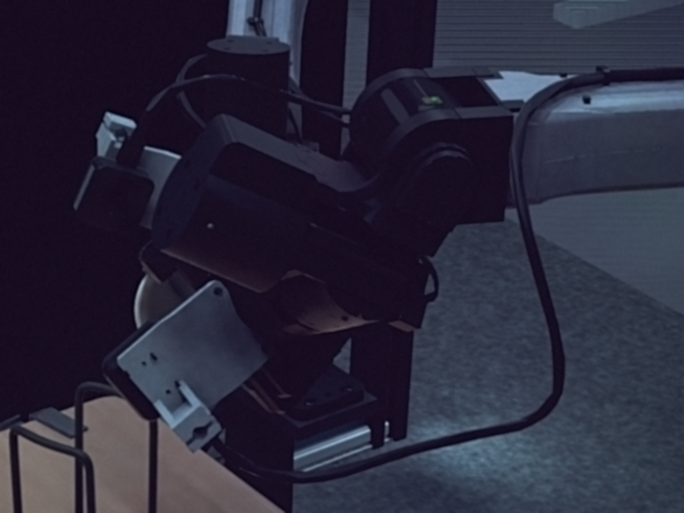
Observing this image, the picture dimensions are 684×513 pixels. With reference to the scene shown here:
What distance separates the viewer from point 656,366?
3.051 m

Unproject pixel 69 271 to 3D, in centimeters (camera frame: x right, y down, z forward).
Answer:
(-35.2, 1.9, 274.8)

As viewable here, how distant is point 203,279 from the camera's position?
113.4cm

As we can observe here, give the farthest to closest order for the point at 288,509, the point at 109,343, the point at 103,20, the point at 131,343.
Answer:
the point at 109,343, the point at 103,20, the point at 288,509, the point at 131,343

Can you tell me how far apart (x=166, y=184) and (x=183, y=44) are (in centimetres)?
165.5

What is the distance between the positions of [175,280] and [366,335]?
1.480 m

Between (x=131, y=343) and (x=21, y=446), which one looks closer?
(x=131, y=343)

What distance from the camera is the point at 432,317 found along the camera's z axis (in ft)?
10.351

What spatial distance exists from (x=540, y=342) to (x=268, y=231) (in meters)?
2.097

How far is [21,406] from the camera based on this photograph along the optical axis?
9.093 feet

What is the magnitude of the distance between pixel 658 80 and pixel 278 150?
0.200m

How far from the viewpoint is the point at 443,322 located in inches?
123.67

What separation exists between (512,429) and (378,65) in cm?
154.1

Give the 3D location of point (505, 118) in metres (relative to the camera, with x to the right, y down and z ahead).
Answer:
(0.079, -0.067, 1.031)

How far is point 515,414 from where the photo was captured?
114.51 inches

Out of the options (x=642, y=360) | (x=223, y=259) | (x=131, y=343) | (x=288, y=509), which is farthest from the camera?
(x=642, y=360)

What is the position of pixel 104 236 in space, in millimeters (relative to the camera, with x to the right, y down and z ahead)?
(-308, -26, 2764)

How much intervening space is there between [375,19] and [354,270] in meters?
1.556

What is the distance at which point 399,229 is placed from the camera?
3.394 feet

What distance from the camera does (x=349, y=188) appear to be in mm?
1050

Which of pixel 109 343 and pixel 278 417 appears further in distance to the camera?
pixel 109 343

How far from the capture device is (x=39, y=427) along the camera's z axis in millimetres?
1667

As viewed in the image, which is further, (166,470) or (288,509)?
(288,509)
